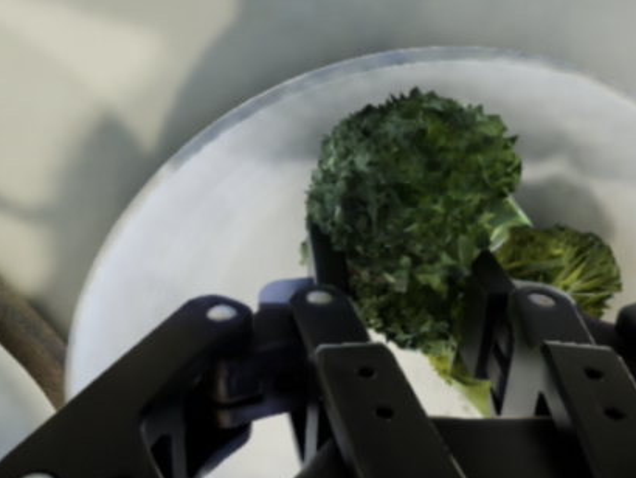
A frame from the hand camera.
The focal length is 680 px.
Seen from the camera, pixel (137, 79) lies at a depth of 0.19 meters.
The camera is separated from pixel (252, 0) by 0.19 meters.
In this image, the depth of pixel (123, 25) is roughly 0.18 meters.
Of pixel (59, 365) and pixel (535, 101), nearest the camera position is pixel (535, 101).
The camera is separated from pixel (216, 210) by 0.19 meters.
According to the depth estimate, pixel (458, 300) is 0.15 meters from the camera.
